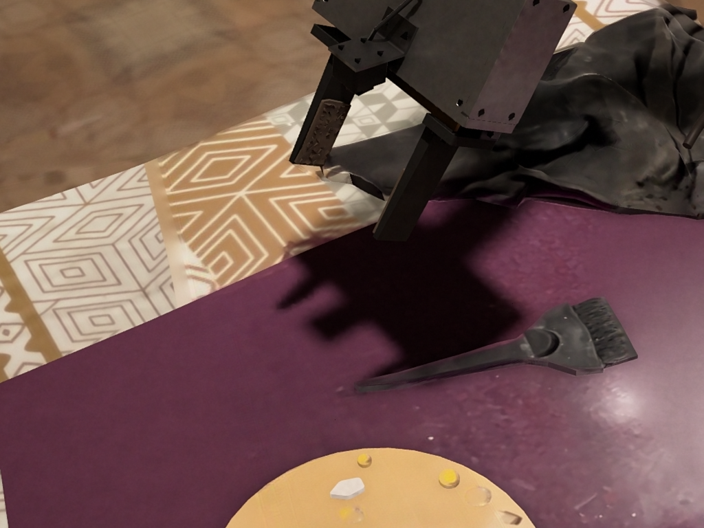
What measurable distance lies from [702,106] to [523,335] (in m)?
0.272

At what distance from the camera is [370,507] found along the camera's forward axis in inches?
36.59

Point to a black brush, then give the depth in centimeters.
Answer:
[574, 344], 101.3 centimeters

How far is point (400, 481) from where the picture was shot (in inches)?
37.07

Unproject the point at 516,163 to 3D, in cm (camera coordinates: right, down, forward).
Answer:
(12.1, -7.3, 112.1)

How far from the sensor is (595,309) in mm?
1040

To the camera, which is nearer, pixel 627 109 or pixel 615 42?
pixel 627 109

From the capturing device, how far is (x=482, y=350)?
1016mm

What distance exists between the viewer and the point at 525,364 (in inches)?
39.89

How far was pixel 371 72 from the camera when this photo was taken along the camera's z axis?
0.868m

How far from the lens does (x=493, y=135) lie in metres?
0.868

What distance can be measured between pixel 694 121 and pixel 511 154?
15.1cm

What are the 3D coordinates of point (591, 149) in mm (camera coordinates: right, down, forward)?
(180, -86, 1147)

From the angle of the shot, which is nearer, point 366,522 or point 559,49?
point 366,522

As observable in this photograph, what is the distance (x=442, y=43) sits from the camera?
0.857 m

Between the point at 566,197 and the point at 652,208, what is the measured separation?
62 millimetres

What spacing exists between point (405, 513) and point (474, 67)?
0.275 m
